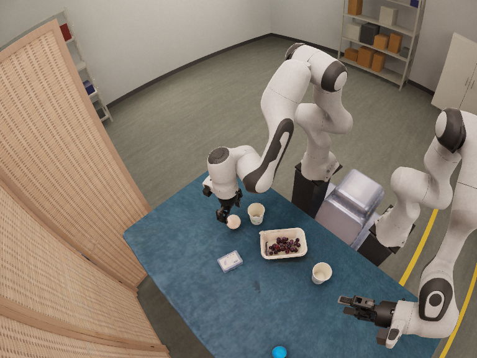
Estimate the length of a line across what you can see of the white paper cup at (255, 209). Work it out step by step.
Actual span ~ 9.8 cm
Endpoints: (255, 202), (255, 224)
Span in pixels = 224 - 202 = 22 px
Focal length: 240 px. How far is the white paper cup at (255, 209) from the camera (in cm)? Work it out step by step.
Depth = focal length * actual span / span in pixels = 240 * 9.8 / 22 = 106.9 cm
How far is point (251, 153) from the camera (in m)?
0.78
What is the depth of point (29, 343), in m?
0.36
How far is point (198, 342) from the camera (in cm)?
134.7
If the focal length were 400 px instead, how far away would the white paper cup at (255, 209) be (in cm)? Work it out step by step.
Depth = focal length * actual span / span in pixels = 400 * 9.8 / 22 = 178.2 cm
